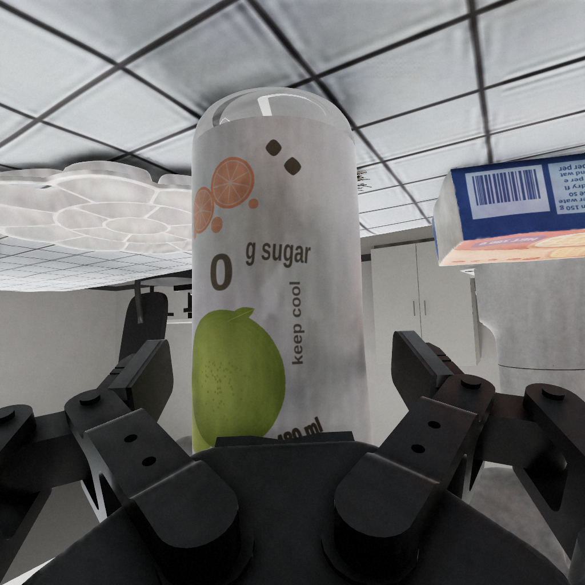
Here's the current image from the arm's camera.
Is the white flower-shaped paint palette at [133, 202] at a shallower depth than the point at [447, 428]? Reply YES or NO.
NO
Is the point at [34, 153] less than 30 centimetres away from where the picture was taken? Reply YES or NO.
YES
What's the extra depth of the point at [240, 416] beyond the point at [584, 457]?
4.0 centimetres
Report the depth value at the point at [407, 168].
20.3 centimetres
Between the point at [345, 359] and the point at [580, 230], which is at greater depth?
the point at [580, 230]
